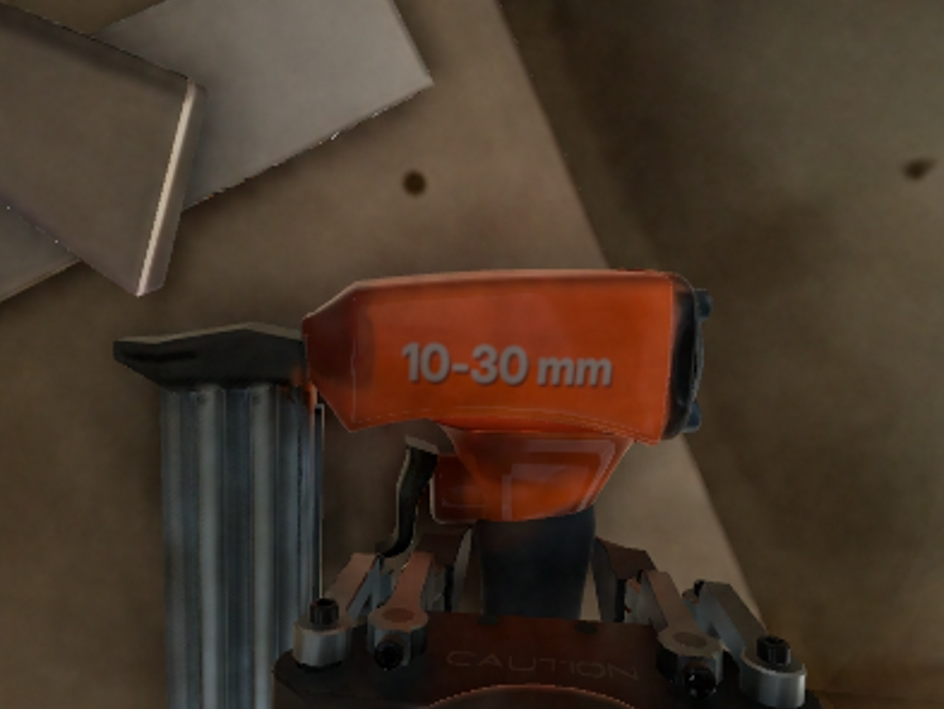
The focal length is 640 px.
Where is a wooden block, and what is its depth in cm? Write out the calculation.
Pixel: (102, 152)
Endpoints: (18, 213), (91, 36)
Size in the image = √((91 − 18)² + (213 − 36)²) = 191 px
True size ≈ 5.0 cm
Distance = focal length × true size ÷ size in the image = 640 × 5.0 ÷ 191 = 16.8 cm
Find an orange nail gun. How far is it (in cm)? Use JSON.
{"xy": [548, 436], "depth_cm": 18.7}
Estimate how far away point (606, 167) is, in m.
0.331
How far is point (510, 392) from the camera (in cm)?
17.7
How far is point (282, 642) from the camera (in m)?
0.200
